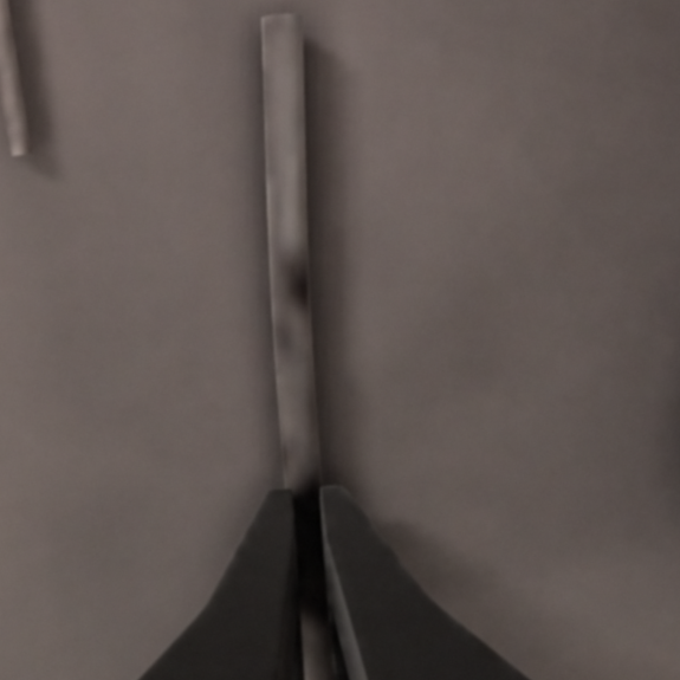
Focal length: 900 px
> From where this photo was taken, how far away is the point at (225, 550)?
12.1 cm
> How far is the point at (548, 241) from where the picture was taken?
12.4 cm
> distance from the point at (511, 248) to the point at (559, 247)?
0.7 cm
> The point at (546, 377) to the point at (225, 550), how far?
5.1 cm
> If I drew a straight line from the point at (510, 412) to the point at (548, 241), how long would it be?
2.4 cm
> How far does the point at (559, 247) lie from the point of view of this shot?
12.5 cm
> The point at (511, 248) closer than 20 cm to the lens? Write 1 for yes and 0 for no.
1
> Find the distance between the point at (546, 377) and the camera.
12.8 cm
